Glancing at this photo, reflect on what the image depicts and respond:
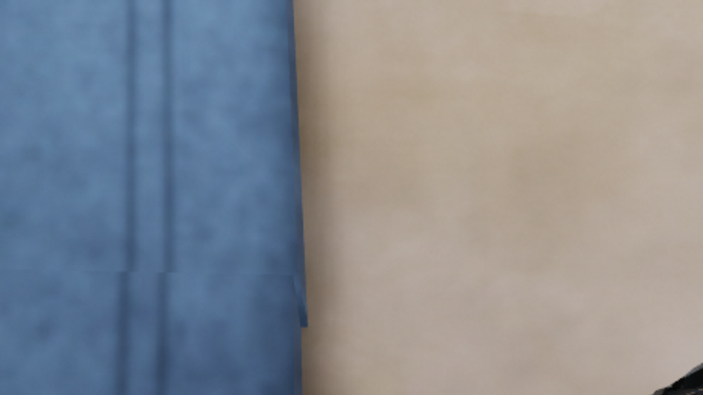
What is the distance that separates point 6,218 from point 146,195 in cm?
1.5

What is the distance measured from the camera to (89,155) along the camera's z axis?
0.465ft

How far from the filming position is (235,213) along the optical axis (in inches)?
5.62

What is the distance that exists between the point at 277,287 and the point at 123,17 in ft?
0.118

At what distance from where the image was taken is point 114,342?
0.135m

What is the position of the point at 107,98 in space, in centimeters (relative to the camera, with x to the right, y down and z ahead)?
(-2.7, -1.1, 14.5)

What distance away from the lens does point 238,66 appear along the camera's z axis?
14.9 cm

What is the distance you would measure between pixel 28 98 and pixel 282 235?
1.25 inches

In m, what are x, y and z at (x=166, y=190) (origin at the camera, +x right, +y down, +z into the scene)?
(-0.020, -0.001, 0.142)

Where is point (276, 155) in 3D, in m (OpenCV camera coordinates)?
(-0.008, -0.005, 0.146)

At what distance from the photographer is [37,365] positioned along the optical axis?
13.3cm

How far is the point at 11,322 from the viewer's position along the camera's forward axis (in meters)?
0.134

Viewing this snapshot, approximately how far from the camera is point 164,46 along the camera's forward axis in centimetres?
14.8

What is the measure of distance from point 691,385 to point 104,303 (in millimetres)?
80

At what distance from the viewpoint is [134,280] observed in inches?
5.42

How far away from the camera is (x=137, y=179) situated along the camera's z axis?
0.465 feet

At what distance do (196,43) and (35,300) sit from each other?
0.035 metres
